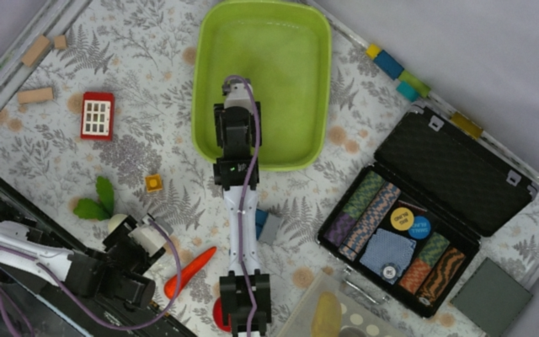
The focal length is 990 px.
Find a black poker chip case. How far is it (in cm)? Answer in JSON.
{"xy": [429, 168], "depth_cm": 205.7}
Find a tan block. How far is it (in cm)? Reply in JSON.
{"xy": [34, 96], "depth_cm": 212.6}
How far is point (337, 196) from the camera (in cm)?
213.6
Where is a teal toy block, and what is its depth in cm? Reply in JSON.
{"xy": [409, 96], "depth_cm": 214.4}
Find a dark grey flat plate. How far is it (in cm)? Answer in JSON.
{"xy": [490, 312], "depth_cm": 210.6}
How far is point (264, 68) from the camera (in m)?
2.152
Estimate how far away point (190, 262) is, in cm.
209.9
